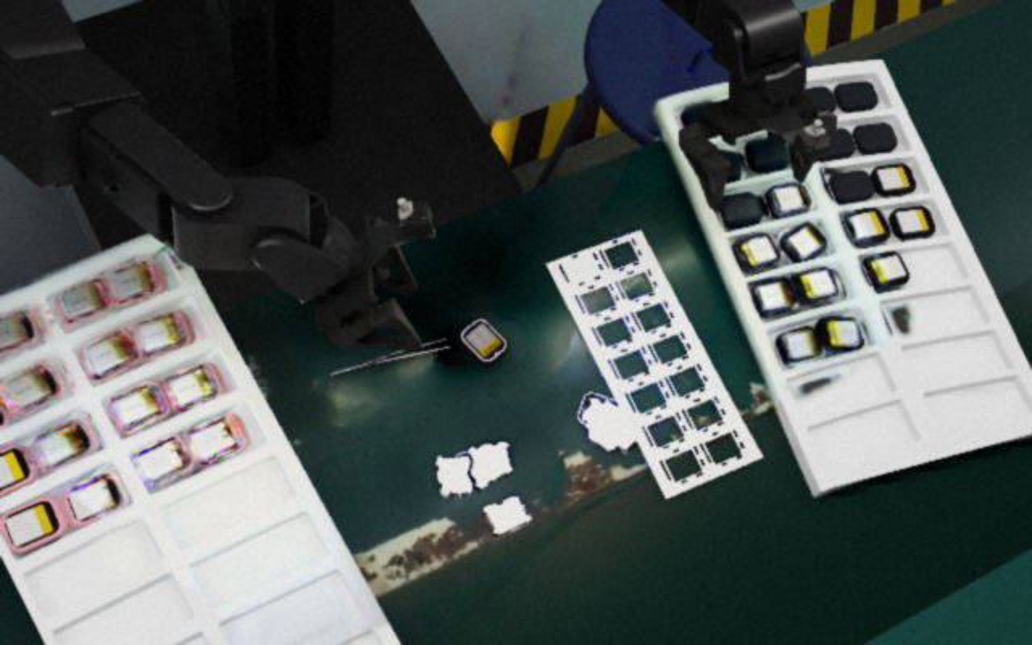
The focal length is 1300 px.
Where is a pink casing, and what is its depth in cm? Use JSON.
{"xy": [124, 411], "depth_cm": 118.2}
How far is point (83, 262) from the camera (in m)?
1.237
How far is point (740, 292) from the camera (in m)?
1.390
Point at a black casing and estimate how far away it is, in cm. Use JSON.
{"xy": [482, 336], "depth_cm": 133.2}
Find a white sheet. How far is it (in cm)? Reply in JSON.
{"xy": [581, 271], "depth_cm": 139.2}
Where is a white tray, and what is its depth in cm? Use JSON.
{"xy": [907, 408], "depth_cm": 136.1}
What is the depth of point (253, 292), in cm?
185.8
